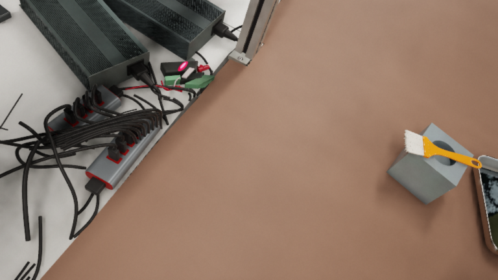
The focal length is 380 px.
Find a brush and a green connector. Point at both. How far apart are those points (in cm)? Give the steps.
Brush: pixel (425, 147), depth: about 64.2 cm
Green connector: pixel (174, 75), depth: about 69.5 cm
Difference across the image: about 45.6 cm
Depth difference = 69.5 - 64.2 = 5.3 cm
Straight-line distance = sqrt(difference across the image^2 + depth difference^2) = sqrt(45.6^2 + 5.3^2) = 45.9 cm
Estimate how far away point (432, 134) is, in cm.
67.1
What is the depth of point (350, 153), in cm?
70.9
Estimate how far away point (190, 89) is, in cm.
67.7
